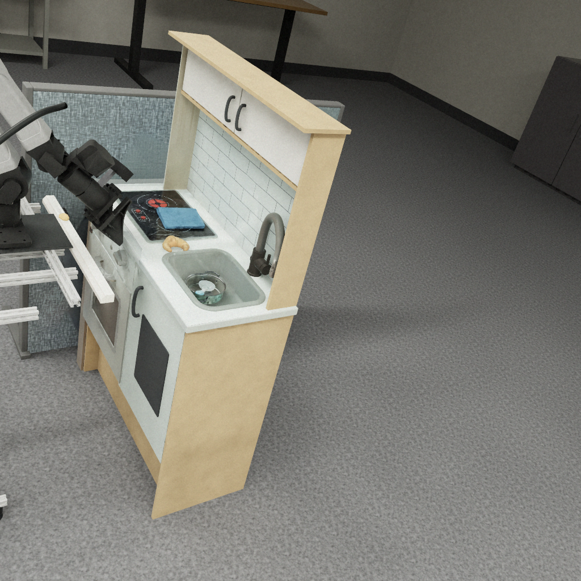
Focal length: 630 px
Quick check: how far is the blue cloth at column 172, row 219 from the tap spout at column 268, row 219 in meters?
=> 0.34 m.
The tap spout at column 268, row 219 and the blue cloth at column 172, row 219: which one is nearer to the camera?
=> The tap spout.
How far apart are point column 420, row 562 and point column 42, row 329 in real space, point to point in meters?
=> 1.34 m.
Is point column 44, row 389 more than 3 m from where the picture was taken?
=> Nope.
